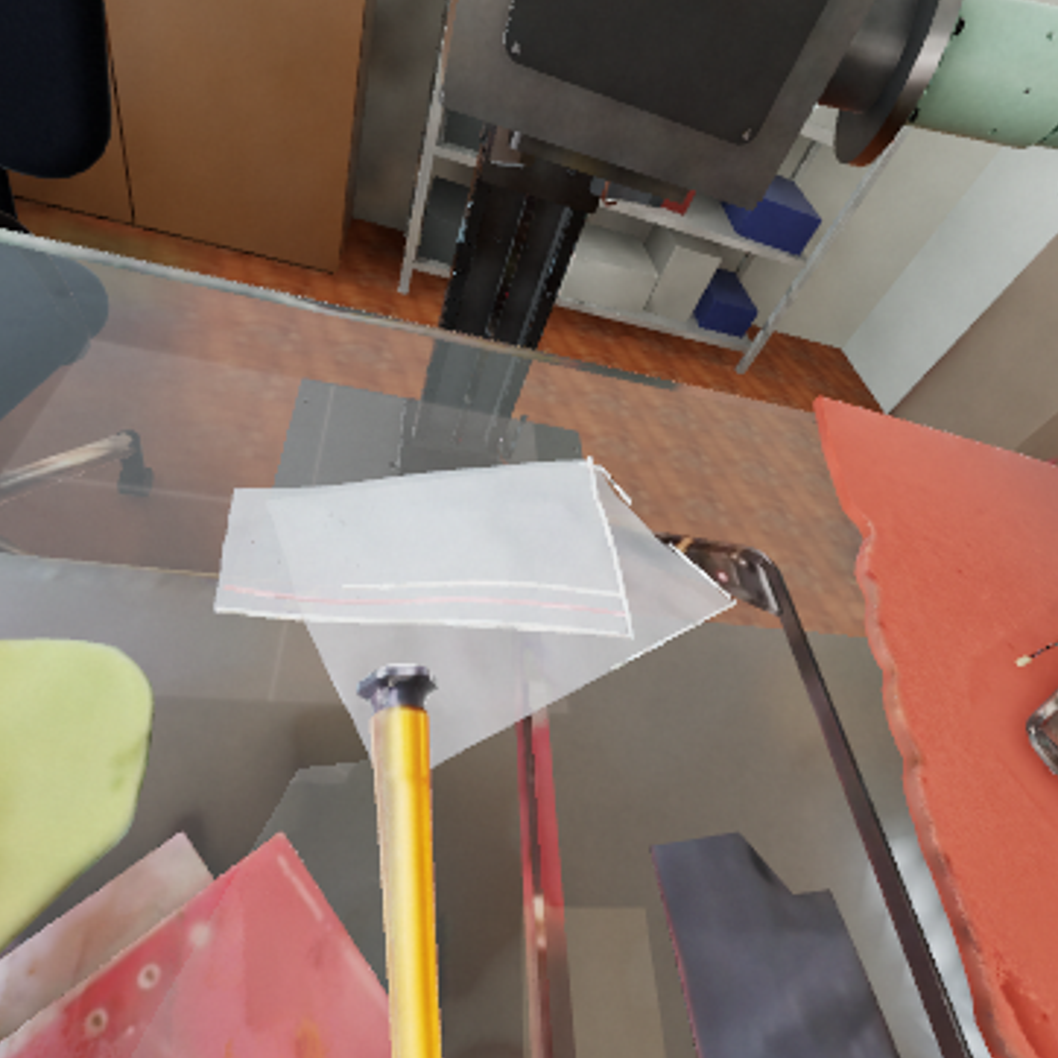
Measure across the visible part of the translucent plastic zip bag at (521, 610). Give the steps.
Actual span ≈ 8.8 cm
Opposite edges: (307, 630), (724, 592)
Apparent span = √((724 − 307)² + (630 − 592)²) = 419 px
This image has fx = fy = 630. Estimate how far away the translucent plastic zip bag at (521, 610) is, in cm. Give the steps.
Distance from the camera = focal length × actual span / apparent span = 630 × 8.8 / 419 = 13.2 cm
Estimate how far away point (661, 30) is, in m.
0.430
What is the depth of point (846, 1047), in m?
0.100
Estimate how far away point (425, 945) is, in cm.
8.7
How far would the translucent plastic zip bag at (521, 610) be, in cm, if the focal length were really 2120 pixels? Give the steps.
Distance from the camera = focal length × actual span / apparent span = 2120 × 8.8 / 419 = 44.5 cm
